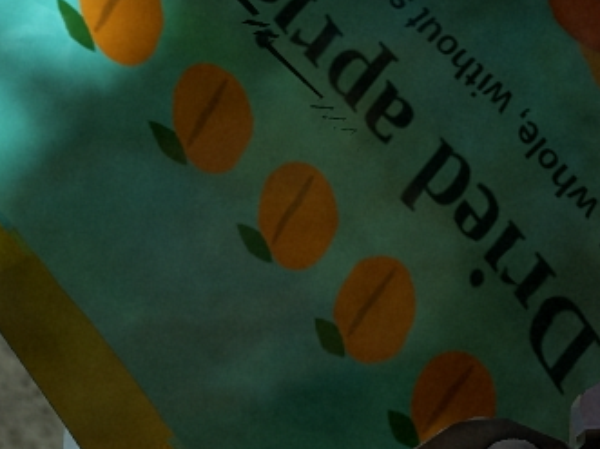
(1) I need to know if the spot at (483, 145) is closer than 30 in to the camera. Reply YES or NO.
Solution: YES
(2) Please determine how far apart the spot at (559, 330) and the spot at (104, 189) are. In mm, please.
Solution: About 109 mm apart.
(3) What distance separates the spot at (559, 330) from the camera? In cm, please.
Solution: Roughly 34.3 cm from the viewpoint.
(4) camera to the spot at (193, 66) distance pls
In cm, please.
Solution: About 36.1 cm from the camera.
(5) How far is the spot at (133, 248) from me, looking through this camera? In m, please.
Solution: Roughly 0.345 m.
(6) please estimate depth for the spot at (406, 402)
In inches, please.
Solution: The spot at (406, 402) sits about 13.1 in away.
